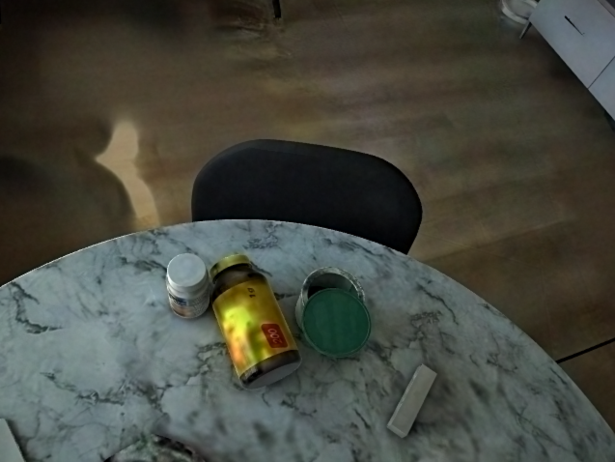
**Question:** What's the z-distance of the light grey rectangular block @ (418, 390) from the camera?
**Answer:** 0.616 m.

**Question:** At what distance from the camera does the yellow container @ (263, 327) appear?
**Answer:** 0.563 m.

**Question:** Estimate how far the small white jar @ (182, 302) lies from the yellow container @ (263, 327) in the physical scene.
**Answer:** 0.107 m.

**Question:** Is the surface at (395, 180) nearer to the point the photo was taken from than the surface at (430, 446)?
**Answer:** Nope.

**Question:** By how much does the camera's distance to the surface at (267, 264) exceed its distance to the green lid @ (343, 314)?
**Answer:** 0.099 m.

